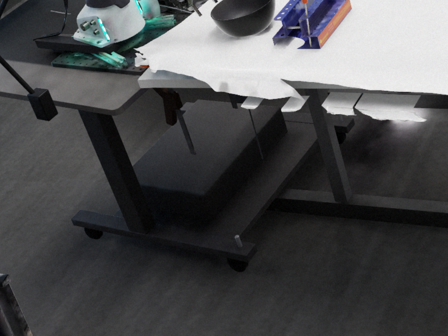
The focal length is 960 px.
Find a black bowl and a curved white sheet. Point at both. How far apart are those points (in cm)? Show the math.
Black bowl: pixel (250, 14), depth: about 232.1 cm
Curved white sheet: pixel (149, 8), depth: about 275.1 cm
Gap across the image: about 27.7 cm
Depth gap = 275.1 - 232.1 = 43.0 cm
Straight-line distance = sqrt(gap across the image^2 + depth gap^2) = sqrt(27.7^2 + 43.0^2) = 51.1 cm
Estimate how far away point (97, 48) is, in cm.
268.5
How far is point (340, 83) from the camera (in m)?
2.036
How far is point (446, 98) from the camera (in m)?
3.415
